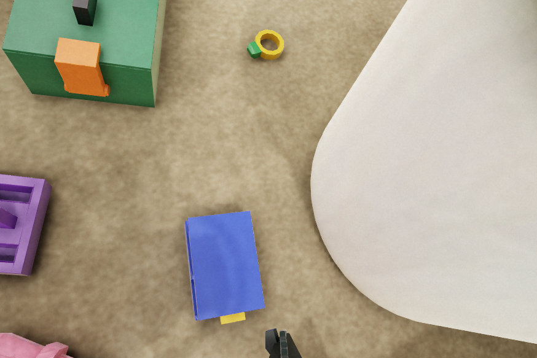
How much space is there between your fingertips and the blue case near (x=228, y=279)? Tell me briefly.
Answer: Around 118 mm to the blue case near (x=228, y=279).
How far ahead of the fingertips, along the approach axis, is the emerald ring near (x=254, y=46)? Tell me briefly.
Answer: Approx. 244 mm.
Based on the wrist camera, what up or down move of the end effector aligns it with the long green box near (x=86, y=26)? Tell me briefly.
Answer: Target offset 118 mm up.
Lateral shift needed to align the end effector with the ring holder near (x=1, y=250)? Reply in plain English.
Answer: Roughly 183 mm to the left for the ring holder near (x=1, y=250).
How distant is the spot at pixel (x=172, y=35) from the gripper fingertips? Tell me briefly.
Answer: About 281 mm straight-line.
Operator question: is the long green box to the gripper's left in this view?
Answer: yes
how far up or down should you move the gripper, in its own frame, to line up on the emerald ring near (x=254, y=46)? Tell me briefly.
Answer: Estimate: 108 mm up.
